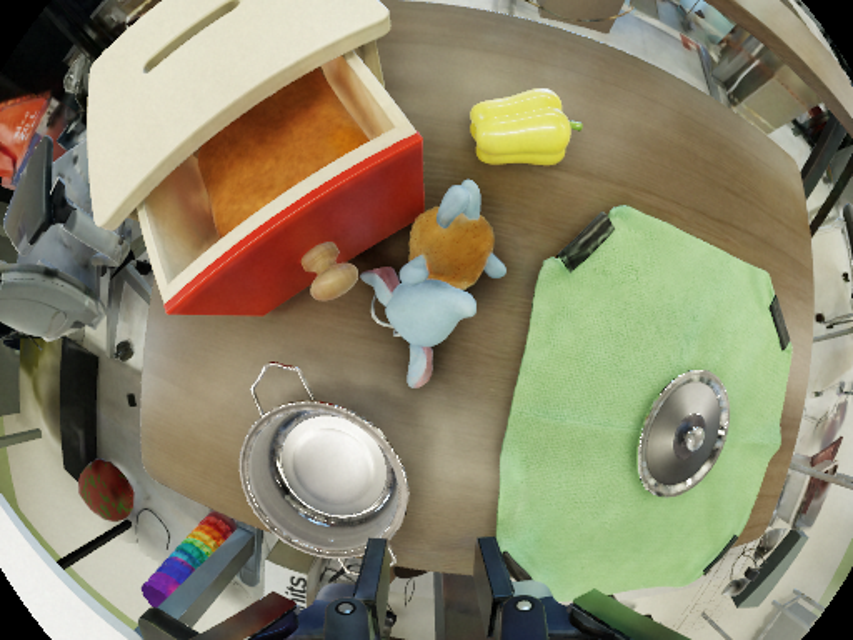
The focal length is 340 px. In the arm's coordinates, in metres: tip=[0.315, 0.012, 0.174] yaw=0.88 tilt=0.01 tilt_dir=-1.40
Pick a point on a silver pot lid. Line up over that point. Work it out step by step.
Silver pot lid: pixel (675, 424)
Where the gripper would land: (431, 476)
Offset right in the picture: about 0.169 m
Offset up in the picture: about 0.024 m
Picture right, in the arm's axes = (cos(yaw), sin(yaw)) = (cos(0.88), sin(0.88)) = (0.637, 0.771)
Picture up, in the arm's axes = (-sin(yaw), cos(yaw)) = (-0.771, 0.637)
Move = offset right * picture right + offset up * picture up = 0.169 * (0.637, 0.771) + 0.024 * (-0.771, 0.637) = (0.089, 0.146) m
Target = tip + move = (0.315, 0.012) + (0.089, 0.146) = (0.404, 0.158) m
Length of the move = sqrt(0.089^2 + 0.146^2) = 0.171 m
Already lined up (within 0.02 m)? 0.171 >= 0.02, so no
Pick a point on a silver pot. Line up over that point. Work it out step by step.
Silver pot: pixel (312, 469)
Where the gripper would land: (431, 476)
Offset right in the picture: about -0.076 m
Offset up in the picture: about 0.001 m
Picture right, in the arm's axes = (cos(yaw), sin(yaw)) = (cos(0.88), sin(0.88)) = (0.637, 0.771)
Picture up, in the arm's axes = (-sin(yaw), cos(yaw)) = (-0.771, 0.637)
Move = offset right * picture right + offset up * picture up = -0.076 * (0.637, 0.771) + 0.001 * (-0.771, 0.637) = (-0.049, -0.058) m
Target = tip + move = (0.315, 0.012) + (-0.049, -0.058) = (0.266, -0.046) m
Length of the move = sqrt((-0.049)^2 + (-0.058)^2) = 0.076 m
Already lined up (within 0.02 m)? 0.076 >= 0.02, so no
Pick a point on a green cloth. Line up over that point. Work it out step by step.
Green cloth: pixel (662, 299)
Where the gripper would land: (431, 476)
Offset right in the picture: about 0.158 m
Offset up in the picture: about 0.111 m
Picture right, in the arm's axes = (cos(yaw), sin(yaw)) = (cos(0.88), sin(0.88)) = (0.637, 0.771)
Picture up, in the arm's axes = (-sin(yaw), cos(yaw)) = (-0.771, 0.637)
Move = offset right * picture right + offset up * picture up = 0.158 * (0.637, 0.771) + 0.111 * (-0.771, 0.637) = (0.015, 0.193) m
Target = tip + move = (0.315, 0.012) + (0.015, 0.193) = (0.330, 0.205) m
Length of the move = sqrt(0.015^2 + 0.193^2) = 0.194 m
Already lined up (within 0.02 m)? 0.194 >= 0.02, so no
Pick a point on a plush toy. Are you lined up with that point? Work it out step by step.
Plush toy: pixel (455, 252)
Where the gripper would land: (431, 476)
Offset right in the picture: about 0.011 m
Offset up in the picture: about 0.128 m
Picture right, in the arm's axes = (cos(yaw), sin(yaw)) = (cos(0.88), sin(0.88)) = (0.637, 0.771)
Picture up, in the arm's axes = (-sin(yaw), cos(yaw)) = (-0.771, 0.637)
Move = offset right * picture right + offset up * picture up = 0.011 * (0.637, 0.771) + 0.128 * (-0.771, 0.637) = (-0.092, 0.090) m
Target = tip + move = (0.315, 0.012) + (-0.092, 0.090) = (0.223, 0.102) m
Length of the move = sqrt((-0.092)^2 + 0.090^2) = 0.129 m
Lined up (within 0.02 m)? 0.129 >= 0.02, so no
